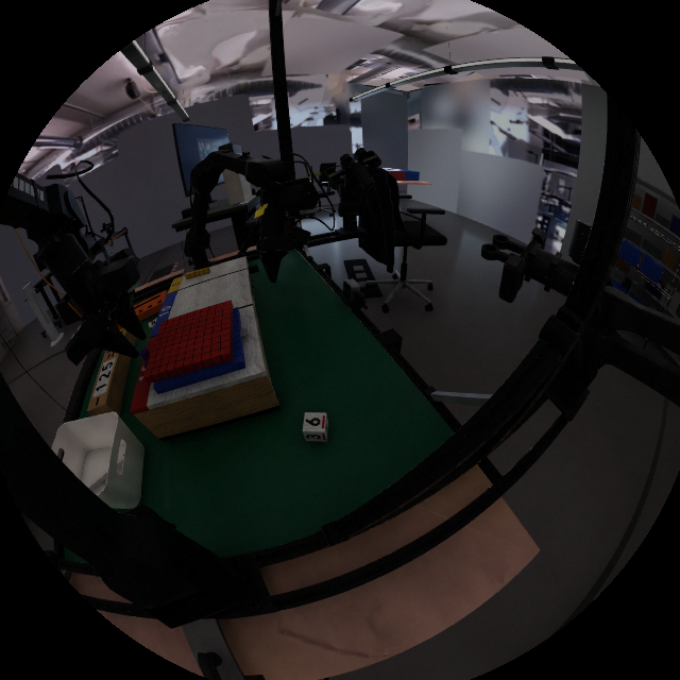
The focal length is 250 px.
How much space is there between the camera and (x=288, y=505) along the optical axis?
0.260 metres

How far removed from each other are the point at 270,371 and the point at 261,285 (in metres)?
0.341

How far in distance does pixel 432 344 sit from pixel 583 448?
126.7 cm

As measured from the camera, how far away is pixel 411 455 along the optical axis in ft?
0.995

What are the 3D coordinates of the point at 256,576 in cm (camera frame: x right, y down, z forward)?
(-9.1, 25.9, 17.7)

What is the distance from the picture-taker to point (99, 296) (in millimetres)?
208

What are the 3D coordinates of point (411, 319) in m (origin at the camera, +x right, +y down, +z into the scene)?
(0.548, -0.158, 1.858)

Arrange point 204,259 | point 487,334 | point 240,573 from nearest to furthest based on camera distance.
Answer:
1. point 240,573
2. point 204,259
3. point 487,334

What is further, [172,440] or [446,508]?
[172,440]

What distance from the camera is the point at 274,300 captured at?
0.613 m

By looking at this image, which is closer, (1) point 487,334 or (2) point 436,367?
(2) point 436,367

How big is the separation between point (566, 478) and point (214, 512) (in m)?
1.563

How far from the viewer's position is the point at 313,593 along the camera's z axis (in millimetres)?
170

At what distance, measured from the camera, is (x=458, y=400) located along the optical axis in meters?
0.306

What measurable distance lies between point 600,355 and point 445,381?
1212 mm

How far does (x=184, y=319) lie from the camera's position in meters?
0.369

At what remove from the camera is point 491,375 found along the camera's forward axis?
1.389 m
